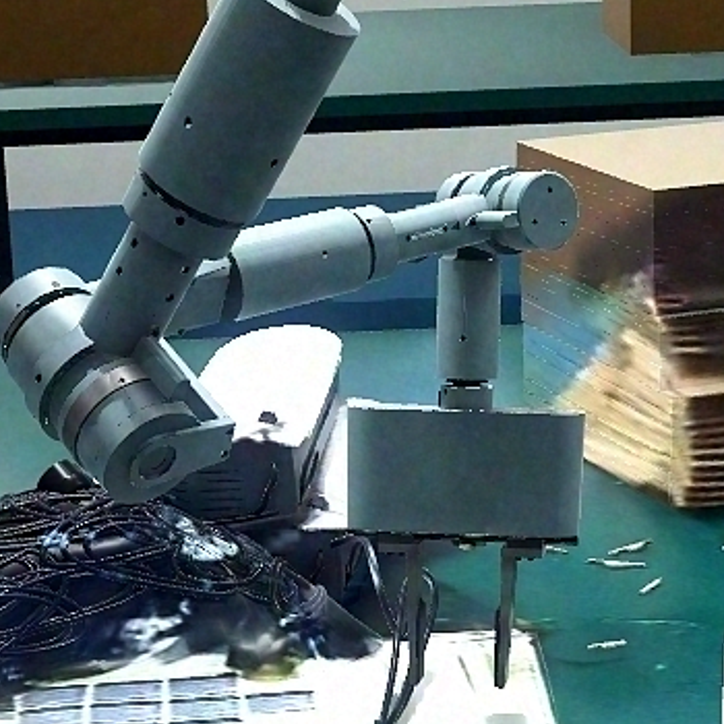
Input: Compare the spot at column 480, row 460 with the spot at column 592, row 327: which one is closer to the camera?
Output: spot at column 480, row 460
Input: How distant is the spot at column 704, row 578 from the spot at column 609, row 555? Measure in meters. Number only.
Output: 0.1
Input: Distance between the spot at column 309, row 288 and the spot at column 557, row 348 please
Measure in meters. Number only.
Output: 0.9
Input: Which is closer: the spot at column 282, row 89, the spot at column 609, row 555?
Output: spot at column 282, row 89
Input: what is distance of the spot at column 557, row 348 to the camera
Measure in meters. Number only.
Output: 2.4
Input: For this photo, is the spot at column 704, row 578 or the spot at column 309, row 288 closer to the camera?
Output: spot at column 309, row 288
